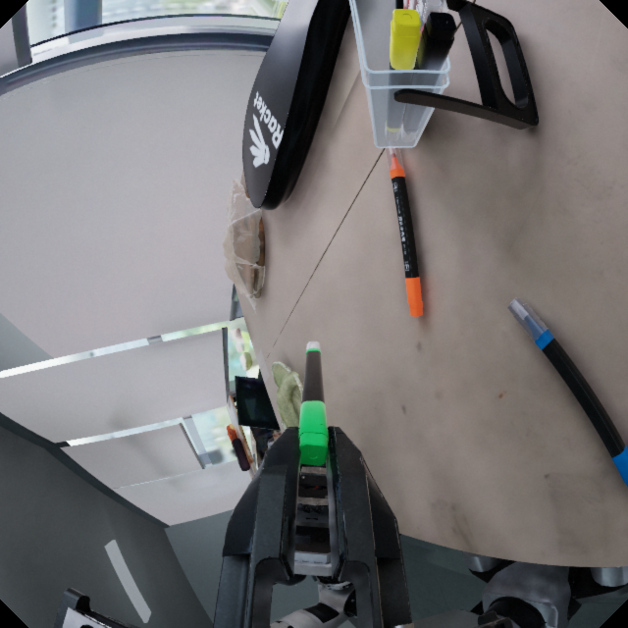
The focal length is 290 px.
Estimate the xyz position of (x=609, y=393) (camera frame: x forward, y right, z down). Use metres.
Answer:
(0.101, 0.169, 0.046)

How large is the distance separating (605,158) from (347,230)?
26.1 centimetres

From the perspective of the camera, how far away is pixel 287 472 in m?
0.071

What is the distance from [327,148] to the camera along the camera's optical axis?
312mm

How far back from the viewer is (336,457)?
79 millimetres

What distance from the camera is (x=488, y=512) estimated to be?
188mm

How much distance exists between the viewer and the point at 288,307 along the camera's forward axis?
1.731 ft

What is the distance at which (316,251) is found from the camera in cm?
39.1

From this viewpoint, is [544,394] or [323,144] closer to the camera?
[544,394]

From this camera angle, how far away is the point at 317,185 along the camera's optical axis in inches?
13.85

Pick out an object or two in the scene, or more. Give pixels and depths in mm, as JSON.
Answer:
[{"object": "black racket bag", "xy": [286, 97], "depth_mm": 284}, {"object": "blue-capped pen", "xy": [581, 388], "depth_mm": 112}, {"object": "brown package", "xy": [241, 257], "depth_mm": 560}, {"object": "orange-capped pen", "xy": [403, 210], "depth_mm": 219}]

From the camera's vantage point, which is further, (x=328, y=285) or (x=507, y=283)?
(x=328, y=285)

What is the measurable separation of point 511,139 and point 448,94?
0.063m

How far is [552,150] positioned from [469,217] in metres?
0.078

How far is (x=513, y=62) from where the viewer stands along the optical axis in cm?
9.7

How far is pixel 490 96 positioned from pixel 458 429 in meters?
0.245

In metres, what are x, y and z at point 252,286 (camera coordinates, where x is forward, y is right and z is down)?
(0.627, -0.134, -0.061)

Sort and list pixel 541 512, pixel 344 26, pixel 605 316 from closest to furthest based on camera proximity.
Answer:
pixel 605 316 → pixel 541 512 → pixel 344 26
